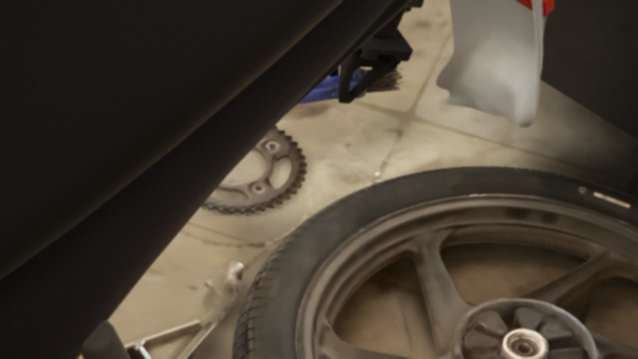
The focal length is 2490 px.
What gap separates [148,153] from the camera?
170.2 centimetres

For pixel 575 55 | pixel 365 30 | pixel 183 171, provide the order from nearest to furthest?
pixel 183 171 → pixel 365 30 → pixel 575 55

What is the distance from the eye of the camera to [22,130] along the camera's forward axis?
5.446ft

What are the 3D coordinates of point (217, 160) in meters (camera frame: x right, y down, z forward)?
(-0.074, -0.014, 1.813)

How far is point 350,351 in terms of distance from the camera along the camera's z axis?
262.6cm

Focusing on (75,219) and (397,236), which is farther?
(397,236)

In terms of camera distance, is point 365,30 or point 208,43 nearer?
point 208,43

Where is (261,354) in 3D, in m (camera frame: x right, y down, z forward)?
(-0.059, 0.180, 2.567)

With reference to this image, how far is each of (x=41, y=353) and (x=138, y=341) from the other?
92.8 cm

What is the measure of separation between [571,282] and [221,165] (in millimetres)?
976

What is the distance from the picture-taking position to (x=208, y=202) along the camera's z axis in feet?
9.344

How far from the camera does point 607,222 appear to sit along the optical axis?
2.781m

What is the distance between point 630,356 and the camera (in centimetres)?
264.4

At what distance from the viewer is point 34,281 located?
171.6 centimetres

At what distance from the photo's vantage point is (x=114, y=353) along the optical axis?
1.790m

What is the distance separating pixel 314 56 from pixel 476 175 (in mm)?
959

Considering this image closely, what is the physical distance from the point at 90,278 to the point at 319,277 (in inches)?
37.12
